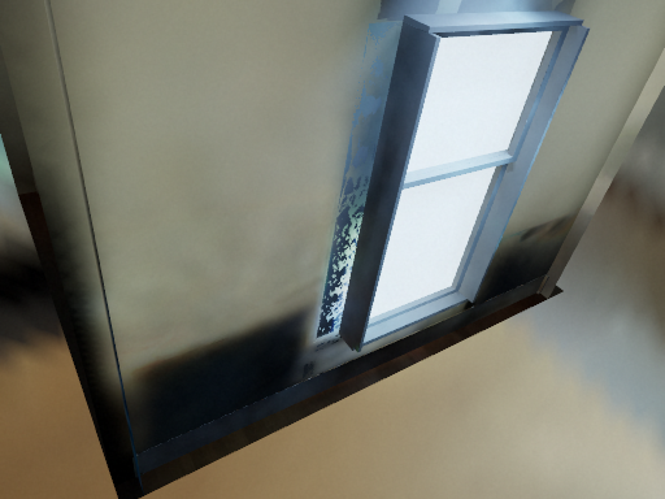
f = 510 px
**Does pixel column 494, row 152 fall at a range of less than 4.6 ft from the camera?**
No.

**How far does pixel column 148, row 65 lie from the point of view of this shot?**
4.4 ft.

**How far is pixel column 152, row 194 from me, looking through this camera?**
5.1 ft.

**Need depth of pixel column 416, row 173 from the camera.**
7.0 ft.

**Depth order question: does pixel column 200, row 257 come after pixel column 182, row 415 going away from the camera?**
No.

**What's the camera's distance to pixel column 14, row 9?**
3.7 ft.

